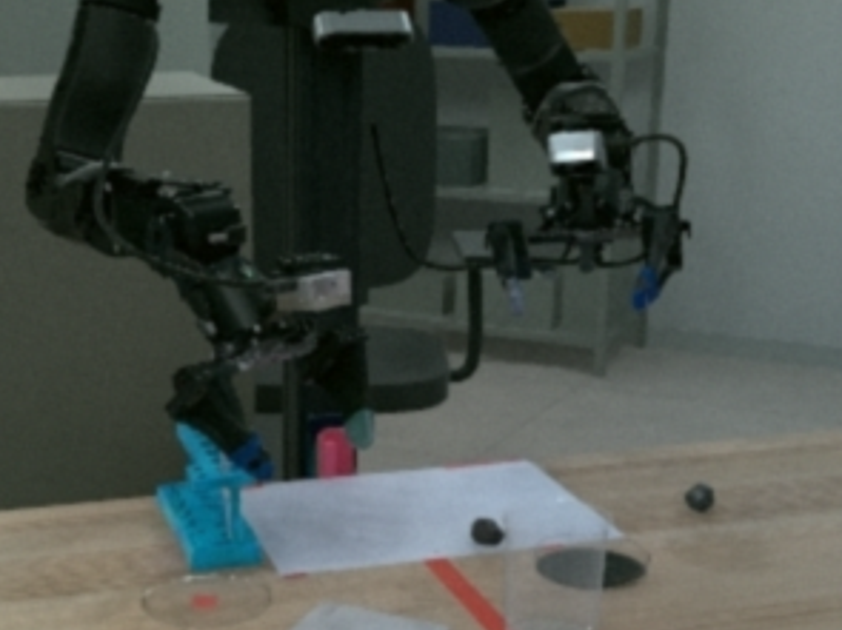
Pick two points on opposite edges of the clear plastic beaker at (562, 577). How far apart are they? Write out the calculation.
Actual span ≈ 6.5 cm
Edges: (505, 577), (602, 577)
Span in the image = 602 - 505 = 97 px
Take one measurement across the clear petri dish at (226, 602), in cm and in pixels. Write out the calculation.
Actual span ≈ 9.7 cm
Edges: (142, 595), (271, 595)
Span in the image = 271 - 142 = 129 px
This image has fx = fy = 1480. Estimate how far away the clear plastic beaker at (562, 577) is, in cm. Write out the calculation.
Depth = focal length · actual span / span in the image = 1480 · 6.5 / 97 = 99.2 cm
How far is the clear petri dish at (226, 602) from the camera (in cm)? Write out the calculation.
Depth = focal length · actual span / span in the image = 1480 · 9.7 / 129 = 111.3 cm
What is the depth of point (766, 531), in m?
1.245
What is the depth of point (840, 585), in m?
1.137
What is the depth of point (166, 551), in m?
1.215
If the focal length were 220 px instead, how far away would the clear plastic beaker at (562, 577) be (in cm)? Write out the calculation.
Depth = focal length · actual span / span in the image = 220 · 6.5 / 97 = 14.7 cm
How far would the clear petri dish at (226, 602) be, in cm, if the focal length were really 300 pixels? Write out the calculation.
Depth = focal length · actual span / span in the image = 300 · 9.7 / 129 = 22.6 cm
